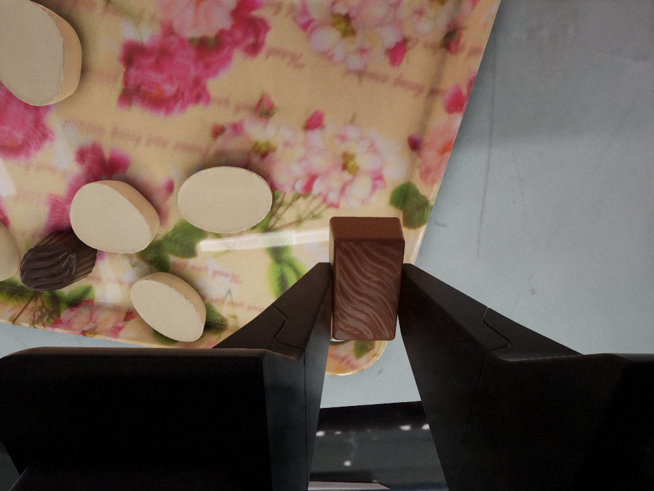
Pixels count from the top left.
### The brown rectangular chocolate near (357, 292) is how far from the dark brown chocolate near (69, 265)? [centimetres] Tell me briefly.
Looks like 14.2 cm.

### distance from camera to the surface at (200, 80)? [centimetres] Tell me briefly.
Around 14.2 cm.

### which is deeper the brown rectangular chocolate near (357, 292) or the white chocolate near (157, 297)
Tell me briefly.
the white chocolate

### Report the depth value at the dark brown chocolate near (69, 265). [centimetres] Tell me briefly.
That's 16.2 cm.

